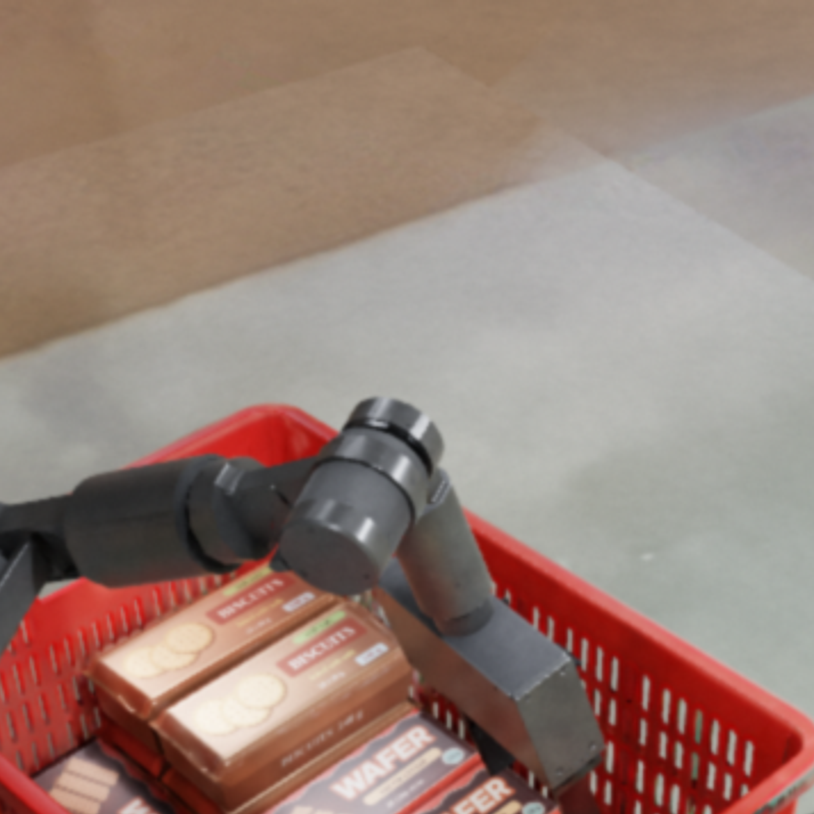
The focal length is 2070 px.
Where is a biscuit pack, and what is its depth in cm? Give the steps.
Pixel: (277, 701)
Opposite edges: (254, 654), (319, 756)
Span in the image = √((319 − 254)² + (756 − 654)²) = 121 px
Actual span ≈ 9.8 cm
Depth = focal length × actual span ÷ span in the image = 2070 × 9.8 ÷ 121 = 167.7 cm
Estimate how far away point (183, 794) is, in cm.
165.3
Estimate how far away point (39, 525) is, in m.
1.26
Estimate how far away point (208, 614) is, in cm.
172.8
